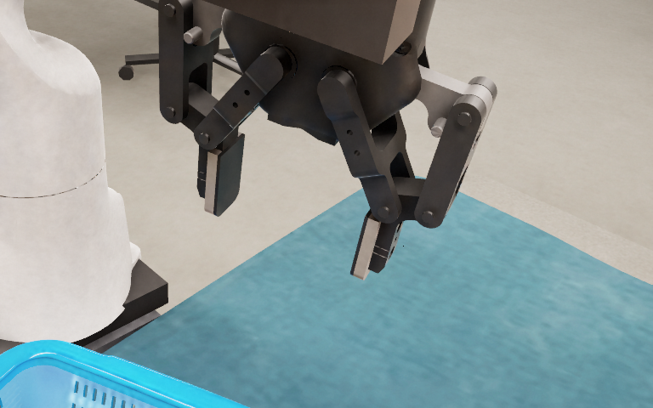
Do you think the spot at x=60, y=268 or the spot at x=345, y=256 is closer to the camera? spot at x=60, y=268
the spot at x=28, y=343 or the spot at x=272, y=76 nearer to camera spot at x=272, y=76
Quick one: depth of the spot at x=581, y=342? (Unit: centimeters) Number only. 72.1
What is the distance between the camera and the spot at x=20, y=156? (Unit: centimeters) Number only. 53.0
